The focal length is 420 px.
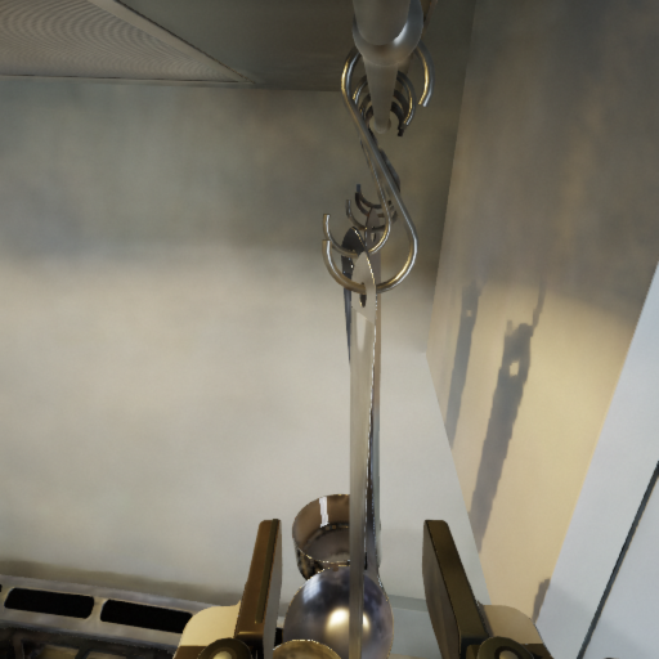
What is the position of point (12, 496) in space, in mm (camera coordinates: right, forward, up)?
(-480, 640, -252)

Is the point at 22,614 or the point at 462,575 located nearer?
the point at 462,575

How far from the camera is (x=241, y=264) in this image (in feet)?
1.515

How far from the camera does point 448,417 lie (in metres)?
0.333

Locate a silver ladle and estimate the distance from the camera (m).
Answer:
[363, 364], 0.153 m

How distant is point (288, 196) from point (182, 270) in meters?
0.148

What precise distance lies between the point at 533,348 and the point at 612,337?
0.056m

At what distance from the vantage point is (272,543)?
118mm

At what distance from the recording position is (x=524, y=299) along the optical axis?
0.194 m

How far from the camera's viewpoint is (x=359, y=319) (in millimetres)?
150

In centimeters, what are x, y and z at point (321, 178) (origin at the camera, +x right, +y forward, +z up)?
(-0.8, 41.9, 15.0)

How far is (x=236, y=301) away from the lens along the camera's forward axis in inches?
18.87

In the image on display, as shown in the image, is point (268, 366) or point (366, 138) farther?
point (268, 366)

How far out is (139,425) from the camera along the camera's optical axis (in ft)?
1.843

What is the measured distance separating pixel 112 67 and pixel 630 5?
1.068ft

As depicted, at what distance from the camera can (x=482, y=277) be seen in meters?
0.268

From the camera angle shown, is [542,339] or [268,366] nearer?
[542,339]

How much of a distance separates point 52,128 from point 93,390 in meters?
0.309
